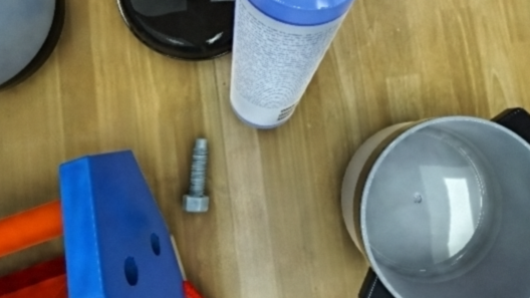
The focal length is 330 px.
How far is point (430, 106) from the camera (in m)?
0.264
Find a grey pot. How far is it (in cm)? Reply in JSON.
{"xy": [411, 192], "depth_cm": 25.4}
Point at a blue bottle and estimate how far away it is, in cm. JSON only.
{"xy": [304, 5], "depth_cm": 11.7}
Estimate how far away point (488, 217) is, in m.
0.252
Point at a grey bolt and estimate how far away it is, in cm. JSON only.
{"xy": [201, 205], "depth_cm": 23.5}
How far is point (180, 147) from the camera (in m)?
0.255
